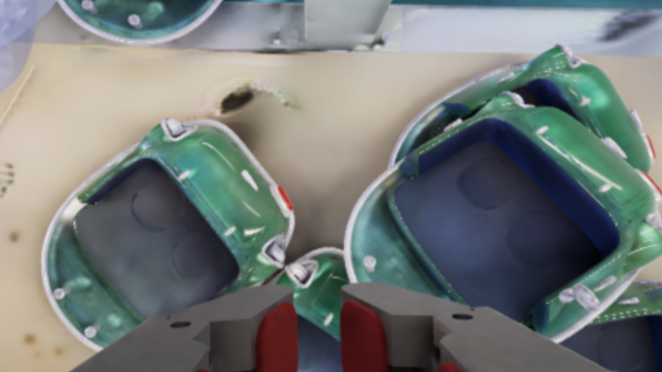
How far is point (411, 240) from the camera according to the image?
0.30 metres

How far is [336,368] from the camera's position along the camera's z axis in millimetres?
351

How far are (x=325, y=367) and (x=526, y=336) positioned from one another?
248 mm

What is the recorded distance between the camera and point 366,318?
0.16m

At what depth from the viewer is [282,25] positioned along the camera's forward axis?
374mm

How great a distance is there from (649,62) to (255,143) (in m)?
0.31

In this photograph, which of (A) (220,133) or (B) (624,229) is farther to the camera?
(A) (220,133)

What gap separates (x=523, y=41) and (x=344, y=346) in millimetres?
306

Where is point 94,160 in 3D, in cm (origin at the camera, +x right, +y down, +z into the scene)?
(-18.3, -2.0, 37.0)

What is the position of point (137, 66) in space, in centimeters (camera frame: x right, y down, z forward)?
(-15.0, -9.2, 37.0)

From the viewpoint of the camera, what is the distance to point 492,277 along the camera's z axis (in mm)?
285

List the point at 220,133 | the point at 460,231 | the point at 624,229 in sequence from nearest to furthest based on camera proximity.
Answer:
the point at 624,229 < the point at 460,231 < the point at 220,133

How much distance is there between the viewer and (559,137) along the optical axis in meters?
0.29

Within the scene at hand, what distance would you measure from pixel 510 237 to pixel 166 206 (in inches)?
8.95

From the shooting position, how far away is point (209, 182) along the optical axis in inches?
12.47

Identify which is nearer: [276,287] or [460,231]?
[276,287]

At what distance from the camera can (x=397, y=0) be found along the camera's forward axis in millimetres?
389

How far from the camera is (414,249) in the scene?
0.984 feet

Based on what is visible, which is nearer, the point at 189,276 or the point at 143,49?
the point at 189,276

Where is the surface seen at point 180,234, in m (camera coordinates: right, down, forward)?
(-0.106, 0.035, 0.343)

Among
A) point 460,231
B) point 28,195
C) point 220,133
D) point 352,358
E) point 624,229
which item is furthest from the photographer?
point 28,195

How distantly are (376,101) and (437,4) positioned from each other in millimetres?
93

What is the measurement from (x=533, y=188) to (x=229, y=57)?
0.23m
